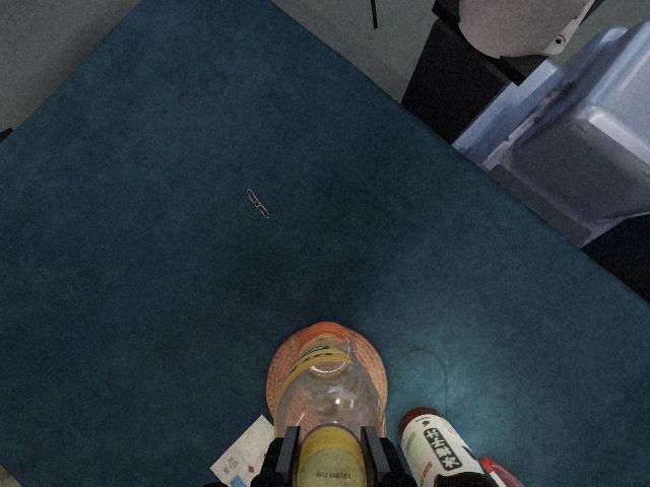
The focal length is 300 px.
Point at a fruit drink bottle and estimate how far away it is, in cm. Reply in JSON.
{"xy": [326, 374], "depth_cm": 17.5}
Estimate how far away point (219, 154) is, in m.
0.429
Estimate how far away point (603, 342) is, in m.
0.395
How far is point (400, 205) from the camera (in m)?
0.418
